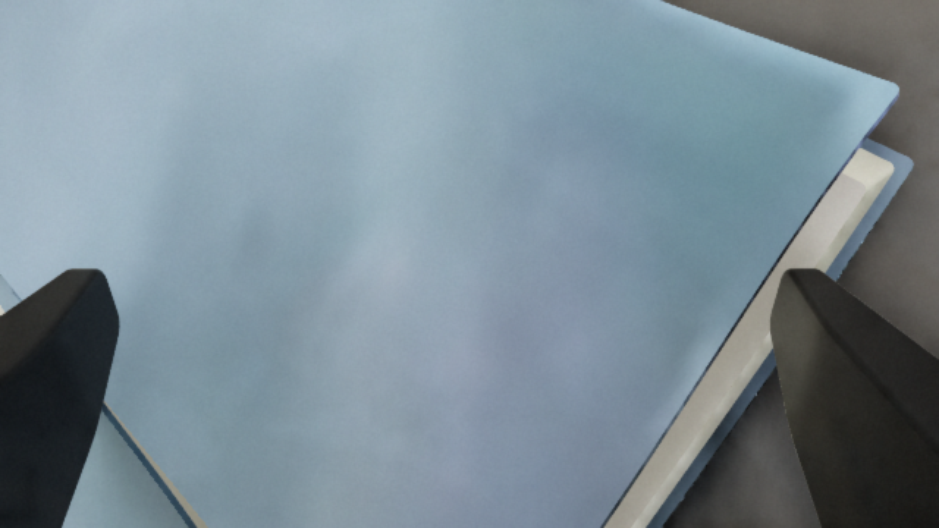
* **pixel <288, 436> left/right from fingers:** left: 0.026 metres
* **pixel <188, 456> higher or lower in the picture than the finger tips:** lower
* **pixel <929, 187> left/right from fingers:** right: 0.069 metres
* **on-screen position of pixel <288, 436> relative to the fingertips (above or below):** below
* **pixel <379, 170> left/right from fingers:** left: 0.011 metres
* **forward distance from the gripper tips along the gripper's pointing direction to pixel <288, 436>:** 0.005 metres
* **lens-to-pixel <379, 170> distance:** 0.142 metres
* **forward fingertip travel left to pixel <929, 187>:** 0.018 metres
